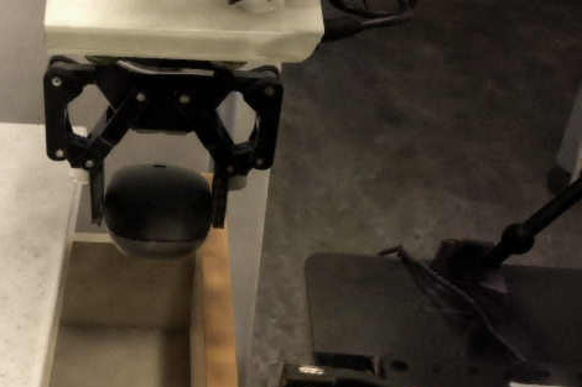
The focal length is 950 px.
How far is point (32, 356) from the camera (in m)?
0.506
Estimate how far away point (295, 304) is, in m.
1.967
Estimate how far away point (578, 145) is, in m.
2.284
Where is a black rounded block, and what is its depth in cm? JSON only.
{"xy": [172, 203], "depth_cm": 58.3}
